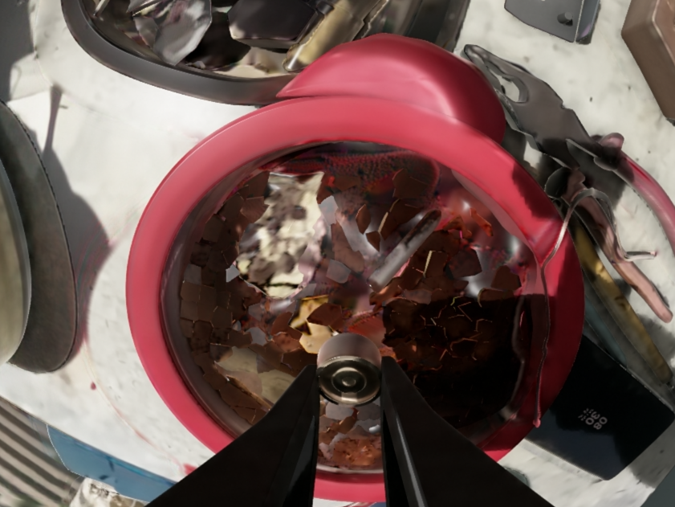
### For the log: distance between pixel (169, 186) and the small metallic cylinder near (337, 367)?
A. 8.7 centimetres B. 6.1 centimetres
A.

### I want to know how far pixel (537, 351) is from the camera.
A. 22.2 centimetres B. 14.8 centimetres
B.

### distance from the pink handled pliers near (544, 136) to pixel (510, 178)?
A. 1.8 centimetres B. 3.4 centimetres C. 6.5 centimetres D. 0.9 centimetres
C.

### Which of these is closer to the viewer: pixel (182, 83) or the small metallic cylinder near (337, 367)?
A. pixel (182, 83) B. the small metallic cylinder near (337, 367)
B.

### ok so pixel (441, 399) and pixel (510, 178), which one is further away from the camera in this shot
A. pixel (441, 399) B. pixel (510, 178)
A.

